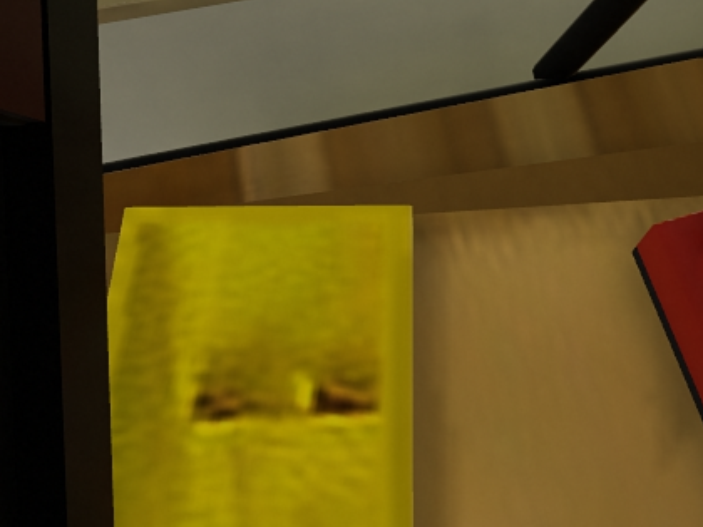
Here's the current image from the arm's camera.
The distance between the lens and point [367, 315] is 137 mm.
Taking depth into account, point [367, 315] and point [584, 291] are 56 mm apart.
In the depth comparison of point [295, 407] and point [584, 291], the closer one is point [295, 407].
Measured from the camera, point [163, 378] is 136 mm away.
